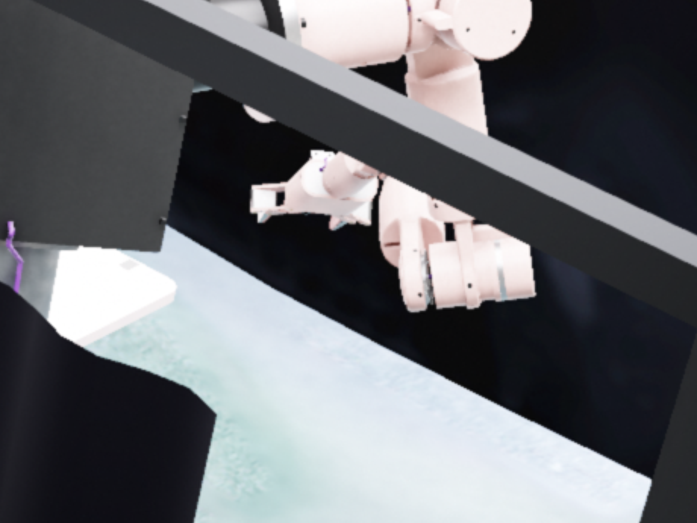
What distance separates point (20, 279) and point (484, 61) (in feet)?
6.311

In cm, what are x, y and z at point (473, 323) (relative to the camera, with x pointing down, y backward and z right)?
(10.1, -464.1, 20.3)

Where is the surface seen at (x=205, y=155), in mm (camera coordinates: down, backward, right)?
(-180, -4870, -244)

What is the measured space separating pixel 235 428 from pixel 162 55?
283.6 cm

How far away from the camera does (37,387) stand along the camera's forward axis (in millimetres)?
1749

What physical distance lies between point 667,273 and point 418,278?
3.369 feet

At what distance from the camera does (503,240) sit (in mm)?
2875

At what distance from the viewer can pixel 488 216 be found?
6.278 feet

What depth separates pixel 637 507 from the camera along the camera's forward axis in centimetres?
487.4

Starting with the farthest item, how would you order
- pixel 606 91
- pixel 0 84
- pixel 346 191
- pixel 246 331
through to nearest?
pixel 246 331, pixel 606 91, pixel 346 191, pixel 0 84

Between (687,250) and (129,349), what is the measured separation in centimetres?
319.8

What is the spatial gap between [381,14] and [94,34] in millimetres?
294

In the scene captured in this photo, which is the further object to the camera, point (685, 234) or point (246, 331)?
point (246, 331)

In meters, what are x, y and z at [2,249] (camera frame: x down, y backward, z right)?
(-0.011, -2.627, -0.318)

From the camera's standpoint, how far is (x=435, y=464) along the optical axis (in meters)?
4.861

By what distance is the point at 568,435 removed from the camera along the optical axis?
4.610m

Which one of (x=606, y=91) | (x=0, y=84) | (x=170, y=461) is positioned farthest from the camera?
(x=606, y=91)

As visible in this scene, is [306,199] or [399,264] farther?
[306,199]

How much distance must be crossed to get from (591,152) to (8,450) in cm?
271.5

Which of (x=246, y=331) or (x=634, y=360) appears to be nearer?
(x=634, y=360)

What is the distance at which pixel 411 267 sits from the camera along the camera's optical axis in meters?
2.868

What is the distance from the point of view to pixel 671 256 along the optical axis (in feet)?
6.045

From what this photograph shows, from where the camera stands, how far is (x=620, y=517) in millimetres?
4833
